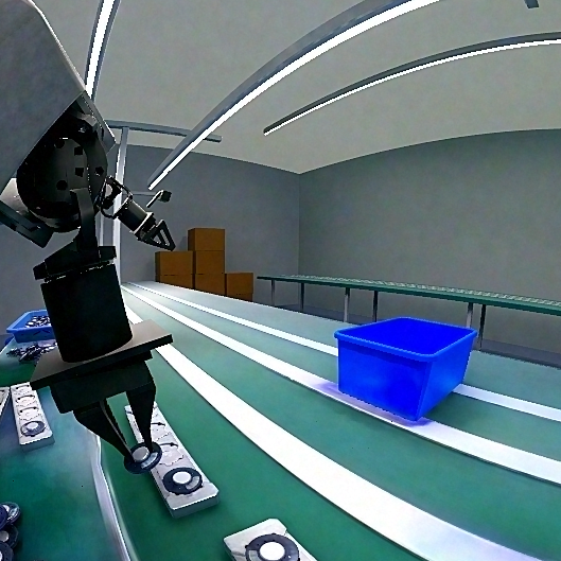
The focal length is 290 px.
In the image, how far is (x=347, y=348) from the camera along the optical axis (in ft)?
1.36

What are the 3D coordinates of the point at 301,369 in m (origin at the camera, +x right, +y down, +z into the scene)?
(0.041, 0.171, 0.542)

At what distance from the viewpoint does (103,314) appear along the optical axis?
15.9 cm

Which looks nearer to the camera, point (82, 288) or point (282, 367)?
point (82, 288)

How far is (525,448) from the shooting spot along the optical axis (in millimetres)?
226

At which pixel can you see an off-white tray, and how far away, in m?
(30, 402), 0.298 m

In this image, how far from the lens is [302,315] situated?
1.14 metres

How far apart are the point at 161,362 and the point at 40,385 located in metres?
0.47

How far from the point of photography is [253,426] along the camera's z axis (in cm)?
33.3

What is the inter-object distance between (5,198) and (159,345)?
0.60 m

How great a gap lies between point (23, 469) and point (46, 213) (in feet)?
0.91

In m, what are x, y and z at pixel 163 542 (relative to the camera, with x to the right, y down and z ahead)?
(-0.091, 0.196, 0.145)

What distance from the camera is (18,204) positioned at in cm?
43.4

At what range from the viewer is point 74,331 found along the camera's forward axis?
0.15 metres

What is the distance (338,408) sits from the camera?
0.39m

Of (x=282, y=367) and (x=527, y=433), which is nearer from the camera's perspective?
(x=527, y=433)

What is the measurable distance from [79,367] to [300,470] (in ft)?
0.74

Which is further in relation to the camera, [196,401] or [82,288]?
[196,401]

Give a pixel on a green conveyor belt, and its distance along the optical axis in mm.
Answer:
[484,504], 164 mm
